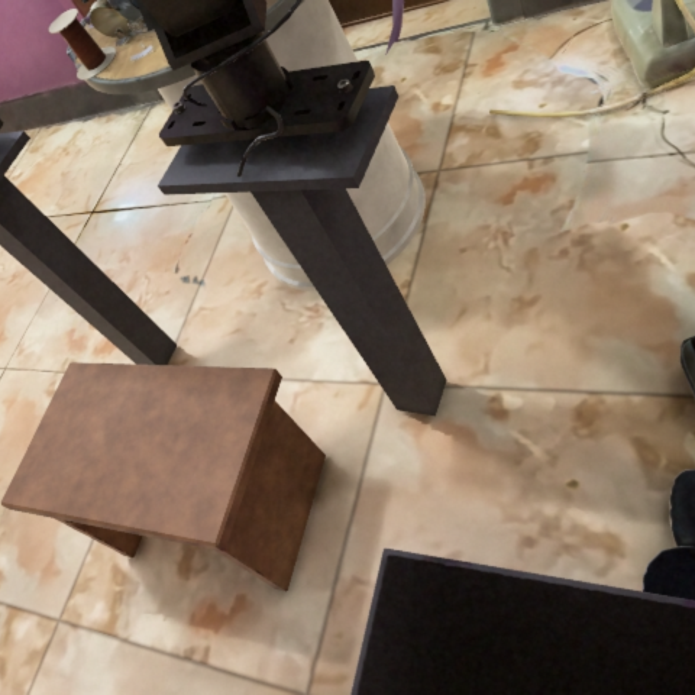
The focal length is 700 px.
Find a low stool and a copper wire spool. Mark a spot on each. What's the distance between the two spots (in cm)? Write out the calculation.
Low stool: at (222, 491), depth ≈ 74.2 cm
Copper wire spool: at (70, 26), depth ≈ 82.4 cm
Gap in the image plane ≈ 55.9 cm
Depth gap = 82.4 - 74.2 = 8.2 cm
Total distance = sqrt(gap in the image plane^2 + depth gap^2) = sqrt(55.9^2 + 8.2^2) = 56.5 cm
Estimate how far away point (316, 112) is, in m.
0.56
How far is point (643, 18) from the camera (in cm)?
109.8
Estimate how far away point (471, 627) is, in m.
0.68
